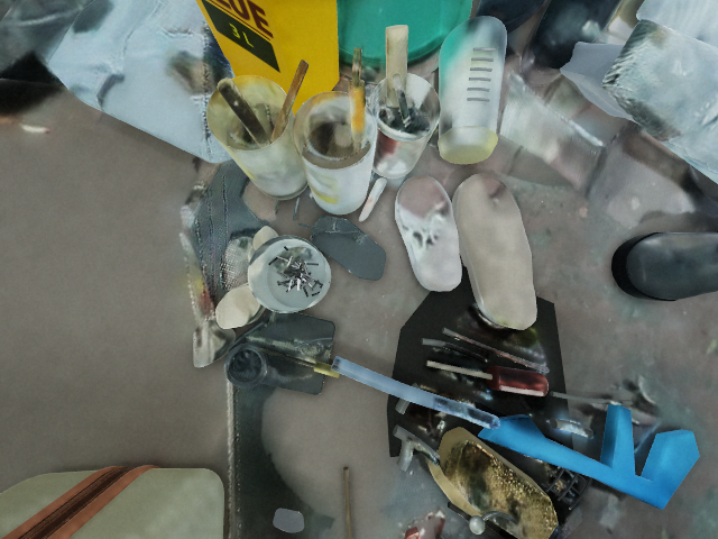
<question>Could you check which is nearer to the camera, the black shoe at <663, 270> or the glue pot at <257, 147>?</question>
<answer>The nearer one is the glue pot.</answer>
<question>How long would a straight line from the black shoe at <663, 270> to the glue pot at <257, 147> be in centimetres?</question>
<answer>The distance is about 50.3 cm.</answer>
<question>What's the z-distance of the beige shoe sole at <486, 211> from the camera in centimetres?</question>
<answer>Somewhere near 31.3 cm.</answer>
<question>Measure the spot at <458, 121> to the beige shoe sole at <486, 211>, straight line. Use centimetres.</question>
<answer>I get 11.1 cm.</answer>
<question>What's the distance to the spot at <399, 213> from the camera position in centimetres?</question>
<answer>It's about 31.8 cm away.</answer>
